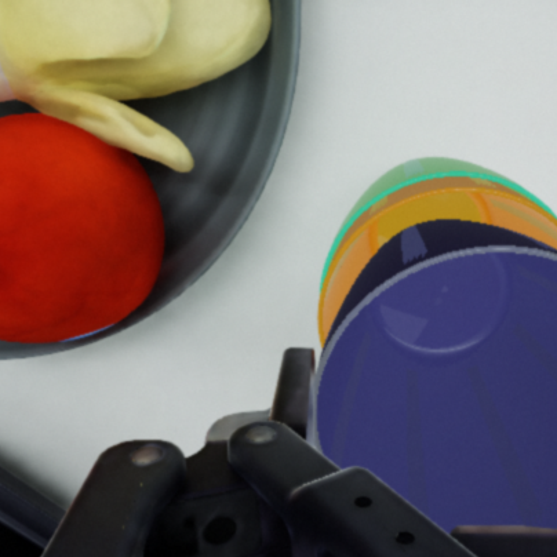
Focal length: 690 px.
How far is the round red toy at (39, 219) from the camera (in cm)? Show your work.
Real size ≈ 7.3 cm
Opposite edges: (39, 113), (39, 343)
Size in the image = 343 - 113 = 230 px
Depth = focal length * real size / size in the image = 690 * 7.3 / 230 = 21.9 cm
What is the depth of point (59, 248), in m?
0.204
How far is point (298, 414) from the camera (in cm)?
13.0
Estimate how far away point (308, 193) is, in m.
0.277
